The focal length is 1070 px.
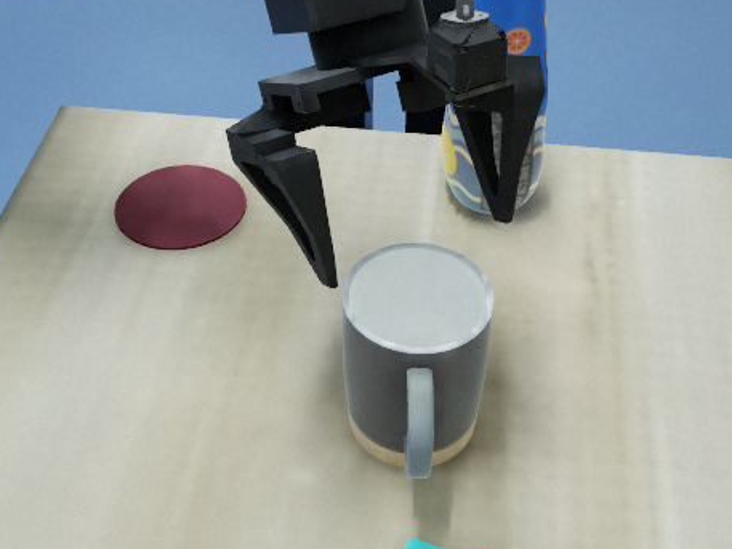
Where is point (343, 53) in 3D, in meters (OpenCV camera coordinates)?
(-0.010, -0.101, 0.489)

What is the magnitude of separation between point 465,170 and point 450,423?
214 mm

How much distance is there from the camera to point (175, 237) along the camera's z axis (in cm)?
73.9

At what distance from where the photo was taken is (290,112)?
0.520 meters

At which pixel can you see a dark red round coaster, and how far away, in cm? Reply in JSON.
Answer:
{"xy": [170, 192], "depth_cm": 77.3}

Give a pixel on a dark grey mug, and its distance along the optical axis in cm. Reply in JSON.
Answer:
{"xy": [410, 317], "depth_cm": 62.4}

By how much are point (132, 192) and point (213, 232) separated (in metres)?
0.075

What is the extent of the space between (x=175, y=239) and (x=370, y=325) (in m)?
0.188

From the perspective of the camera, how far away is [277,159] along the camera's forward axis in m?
0.472

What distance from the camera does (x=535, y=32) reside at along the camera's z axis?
2.192 ft

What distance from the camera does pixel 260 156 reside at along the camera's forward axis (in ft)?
1.592

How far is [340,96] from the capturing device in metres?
0.526

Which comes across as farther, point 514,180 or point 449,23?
point 514,180

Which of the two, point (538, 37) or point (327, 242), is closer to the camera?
point (327, 242)

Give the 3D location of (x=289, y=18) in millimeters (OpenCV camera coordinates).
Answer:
(-35, -118, 492)

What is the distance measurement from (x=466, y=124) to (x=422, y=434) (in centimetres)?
16.4

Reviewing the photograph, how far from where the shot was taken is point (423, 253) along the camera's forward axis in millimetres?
587

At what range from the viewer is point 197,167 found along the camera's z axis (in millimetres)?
795

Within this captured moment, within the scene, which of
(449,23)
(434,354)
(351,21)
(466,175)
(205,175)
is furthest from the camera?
(205,175)
